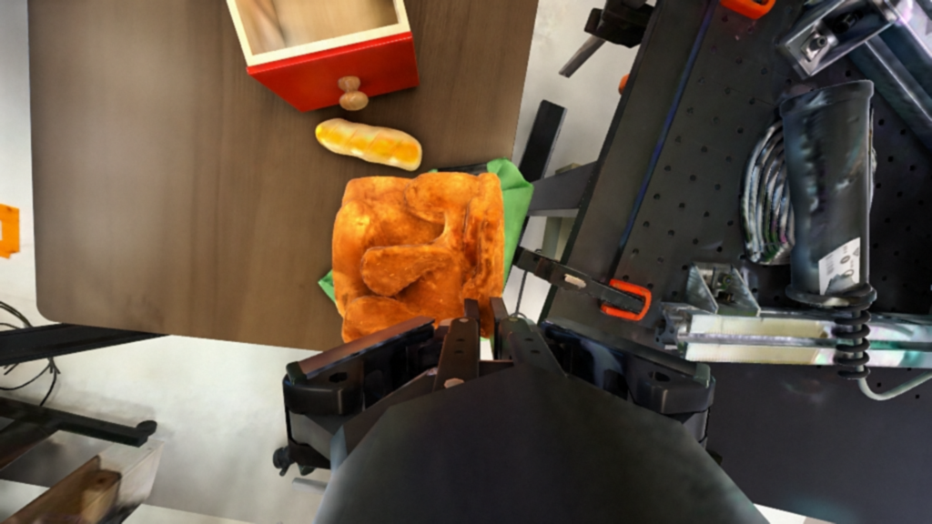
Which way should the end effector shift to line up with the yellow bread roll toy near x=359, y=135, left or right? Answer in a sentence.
The answer is left.
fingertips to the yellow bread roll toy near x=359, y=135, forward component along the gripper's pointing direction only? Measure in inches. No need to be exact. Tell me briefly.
Close to 6 inches.
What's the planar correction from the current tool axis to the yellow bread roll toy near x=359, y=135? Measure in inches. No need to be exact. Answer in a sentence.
Move the gripper 4 inches to the left and 5 inches up.
